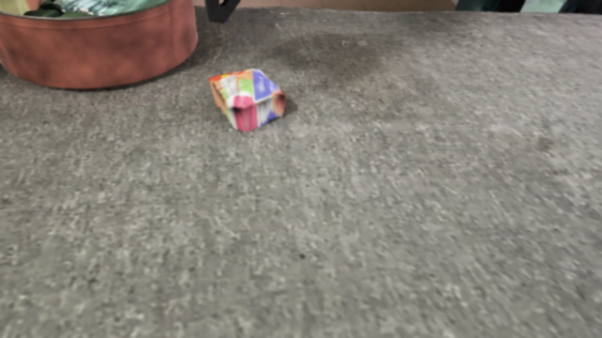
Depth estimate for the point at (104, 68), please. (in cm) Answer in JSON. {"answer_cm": 39.2}
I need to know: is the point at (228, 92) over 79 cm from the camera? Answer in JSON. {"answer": false}
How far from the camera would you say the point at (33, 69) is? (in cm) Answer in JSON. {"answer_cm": 38.8}
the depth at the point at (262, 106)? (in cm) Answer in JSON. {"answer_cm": 36.8}
